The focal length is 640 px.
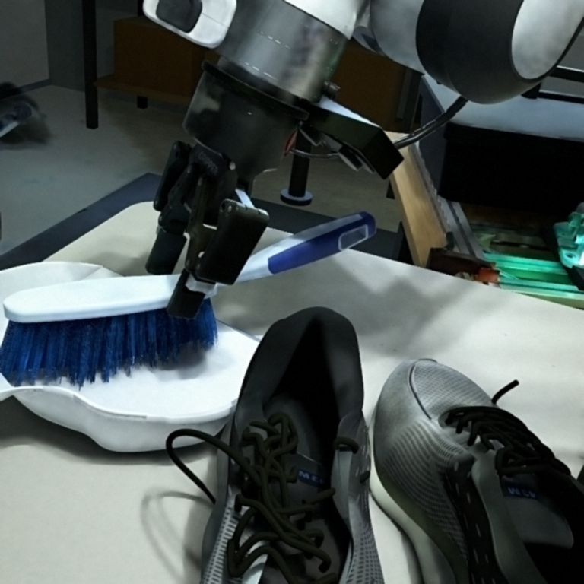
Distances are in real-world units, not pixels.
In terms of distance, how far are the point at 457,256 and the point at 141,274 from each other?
49.4 centimetres

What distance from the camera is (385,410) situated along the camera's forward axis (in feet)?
1.453

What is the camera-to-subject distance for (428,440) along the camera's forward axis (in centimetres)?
38.7

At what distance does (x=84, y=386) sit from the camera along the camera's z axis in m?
0.482

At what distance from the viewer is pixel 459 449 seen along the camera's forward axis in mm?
367

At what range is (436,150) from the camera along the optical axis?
1.242 metres

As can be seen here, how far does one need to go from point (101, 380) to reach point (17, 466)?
3.75 inches

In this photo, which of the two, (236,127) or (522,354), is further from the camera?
(522,354)

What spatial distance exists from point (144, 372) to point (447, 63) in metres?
0.314

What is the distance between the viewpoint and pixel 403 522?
1.321 feet

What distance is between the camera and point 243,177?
0.436 meters

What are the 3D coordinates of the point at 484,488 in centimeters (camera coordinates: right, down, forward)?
(9.8, 10.0, 32.7)

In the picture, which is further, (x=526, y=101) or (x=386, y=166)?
(x=526, y=101)

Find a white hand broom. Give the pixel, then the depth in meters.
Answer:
(131,318), 0.479 meters

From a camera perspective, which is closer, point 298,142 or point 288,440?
point 288,440

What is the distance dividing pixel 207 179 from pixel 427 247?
73.4 cm

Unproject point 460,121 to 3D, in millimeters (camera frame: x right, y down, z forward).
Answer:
(295, -299, 1124)

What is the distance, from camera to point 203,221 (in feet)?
1.501

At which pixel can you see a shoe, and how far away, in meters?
(264, 475), 0.296 meters
